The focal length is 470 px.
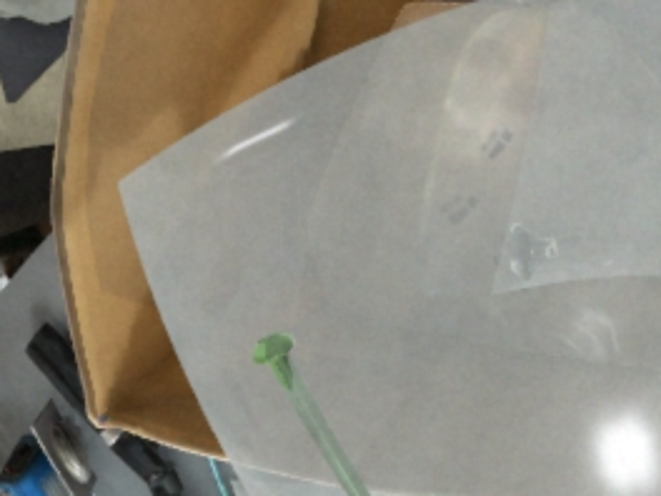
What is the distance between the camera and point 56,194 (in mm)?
119

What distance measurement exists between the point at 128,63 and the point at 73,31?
26mm

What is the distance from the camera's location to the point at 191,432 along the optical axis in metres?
0.13

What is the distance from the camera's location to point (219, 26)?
0.18 metres

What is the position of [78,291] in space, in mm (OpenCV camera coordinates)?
(-76, 10, 128)

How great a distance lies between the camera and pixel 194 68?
0.567 ft

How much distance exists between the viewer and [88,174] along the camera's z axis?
0.13 meters

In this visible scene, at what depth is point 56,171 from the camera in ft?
0.39

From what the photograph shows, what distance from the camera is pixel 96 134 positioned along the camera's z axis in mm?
128

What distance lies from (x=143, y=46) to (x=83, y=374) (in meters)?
0.10

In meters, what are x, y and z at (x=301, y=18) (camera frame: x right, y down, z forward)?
(-0.023, -0.138, 0.264)

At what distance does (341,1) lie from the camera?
281mm

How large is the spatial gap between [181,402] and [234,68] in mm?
143

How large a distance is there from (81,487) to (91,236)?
1.399 ft

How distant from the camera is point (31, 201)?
0.84 meters

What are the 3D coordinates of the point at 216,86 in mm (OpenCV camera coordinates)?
(-51, -70, 195)
